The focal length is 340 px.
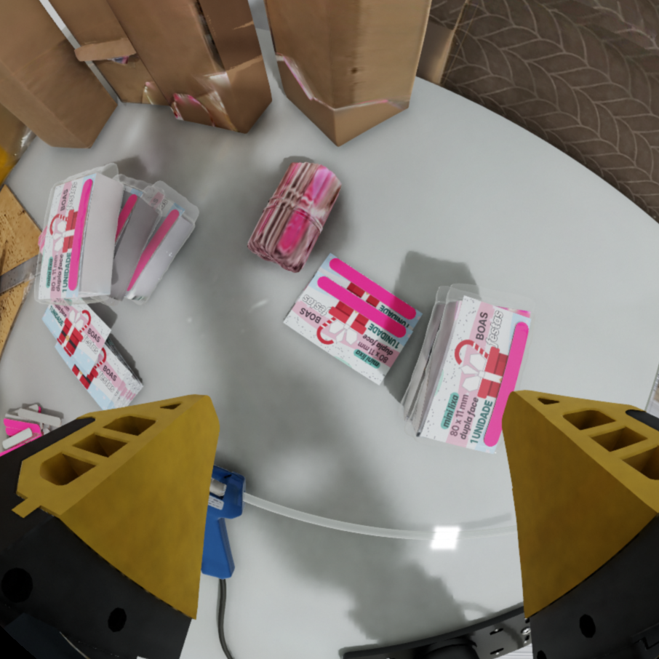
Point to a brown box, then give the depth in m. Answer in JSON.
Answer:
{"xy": [73, 118], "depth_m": 0.252}

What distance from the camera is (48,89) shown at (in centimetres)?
20.0

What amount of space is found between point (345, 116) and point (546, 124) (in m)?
0.23

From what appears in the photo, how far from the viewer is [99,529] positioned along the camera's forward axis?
0.04 m

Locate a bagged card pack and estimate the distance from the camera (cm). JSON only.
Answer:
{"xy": [72, 270], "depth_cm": 17.9}

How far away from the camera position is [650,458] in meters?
0.04

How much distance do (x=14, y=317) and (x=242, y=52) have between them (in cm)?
38.1

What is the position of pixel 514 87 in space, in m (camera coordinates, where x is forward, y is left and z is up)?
(0.247, -0.190, 0.241)

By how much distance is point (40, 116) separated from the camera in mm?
226

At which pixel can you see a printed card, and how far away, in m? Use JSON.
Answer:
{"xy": [376, 353], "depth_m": 0.263}

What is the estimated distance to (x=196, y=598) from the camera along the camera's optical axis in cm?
6.8

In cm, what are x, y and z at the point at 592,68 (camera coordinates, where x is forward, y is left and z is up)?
(17.9, -24.6, 23.2)

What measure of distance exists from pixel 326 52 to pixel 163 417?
0.720ft

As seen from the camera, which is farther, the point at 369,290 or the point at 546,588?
the point at 369,290

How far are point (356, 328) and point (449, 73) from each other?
287 mm

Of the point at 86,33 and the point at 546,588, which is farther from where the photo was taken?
the point at 86,33

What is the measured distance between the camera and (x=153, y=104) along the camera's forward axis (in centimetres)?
29.7

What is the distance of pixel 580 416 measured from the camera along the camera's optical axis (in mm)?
65

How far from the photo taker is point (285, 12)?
0.16m

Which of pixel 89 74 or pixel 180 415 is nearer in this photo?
pixel 180 415
